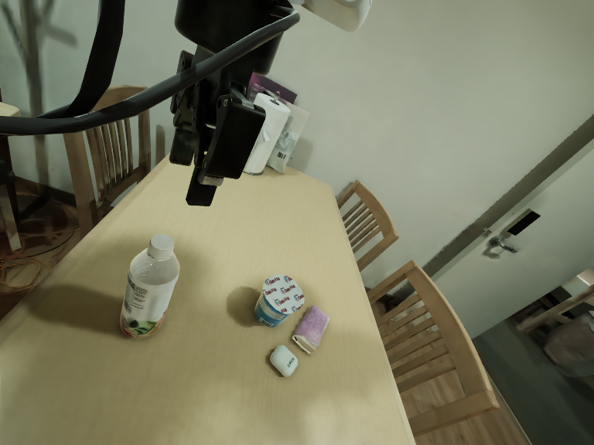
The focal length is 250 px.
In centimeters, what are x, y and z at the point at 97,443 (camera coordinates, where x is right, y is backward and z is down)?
(-25.4, -32.1, 28.2)

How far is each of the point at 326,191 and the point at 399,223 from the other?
638 mm

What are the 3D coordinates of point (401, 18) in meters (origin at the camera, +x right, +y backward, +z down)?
(0.420, -1.014, -0.825)

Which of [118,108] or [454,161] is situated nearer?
[118,108]

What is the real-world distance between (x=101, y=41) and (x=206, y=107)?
13.0 cm

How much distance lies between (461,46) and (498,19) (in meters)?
0.152

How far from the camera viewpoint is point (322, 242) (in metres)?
0.930

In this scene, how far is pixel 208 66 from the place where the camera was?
0.305 feet

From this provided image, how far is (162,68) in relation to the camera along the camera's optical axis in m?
1.070

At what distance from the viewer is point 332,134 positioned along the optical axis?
1278mm

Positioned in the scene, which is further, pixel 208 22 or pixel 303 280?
pixel 303 280

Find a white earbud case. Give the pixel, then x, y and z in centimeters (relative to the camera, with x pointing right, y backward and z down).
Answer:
(281, 355), at (-3.2, -50.0, 26.5)

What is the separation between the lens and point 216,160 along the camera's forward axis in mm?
181

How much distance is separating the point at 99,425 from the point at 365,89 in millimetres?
1343

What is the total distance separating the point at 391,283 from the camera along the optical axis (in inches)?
38.36

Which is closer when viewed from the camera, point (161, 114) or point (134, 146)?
point (161, 114)

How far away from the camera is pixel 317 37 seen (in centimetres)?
103.6

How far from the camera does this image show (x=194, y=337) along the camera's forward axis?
0.470 m

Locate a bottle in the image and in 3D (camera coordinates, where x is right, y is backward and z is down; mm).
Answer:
(148, 285), at (-205, -346, 87)

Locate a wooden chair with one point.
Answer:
(442, 309)
